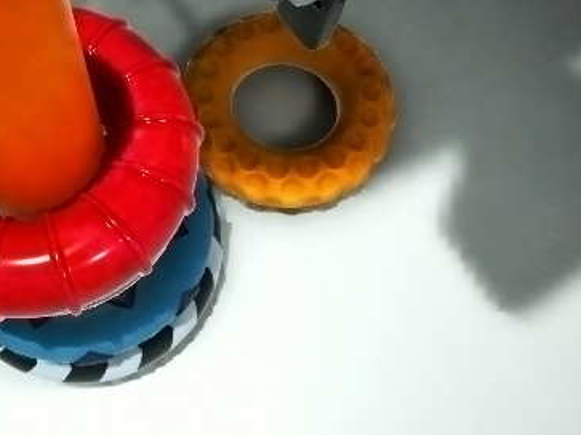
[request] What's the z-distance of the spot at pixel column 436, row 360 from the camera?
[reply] around 291 mm
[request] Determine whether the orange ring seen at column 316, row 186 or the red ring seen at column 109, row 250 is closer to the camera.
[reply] the red ring
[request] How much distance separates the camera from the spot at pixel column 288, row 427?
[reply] around 277 mm
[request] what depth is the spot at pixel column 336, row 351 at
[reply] around 288 mm
